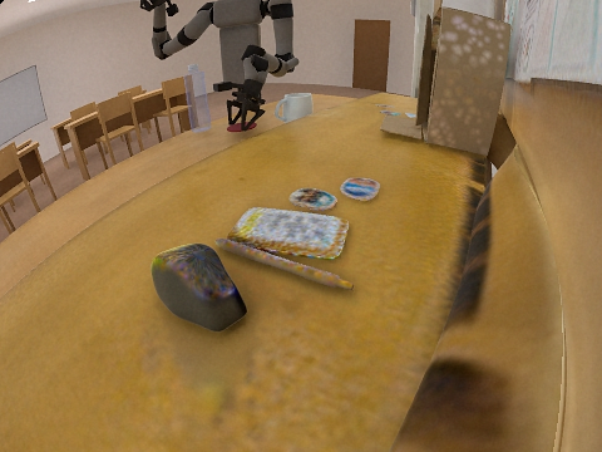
Question: Taking 4 inches as the threshold, is the pen at pixel (x=282, y=263) beyond it from the camera? Write 1 for yes and 0 for no.
Answer: 1

Question: Tell me the distance between the camera and the brown cardboard box at pixel (x=457, y=111). Roughly is fine.
Answer: 19 inches

Question: how far away is the white mug at pixel (x=291, y=102) from the camera in this shot
Roughly is fine.
Answer: 29 inches

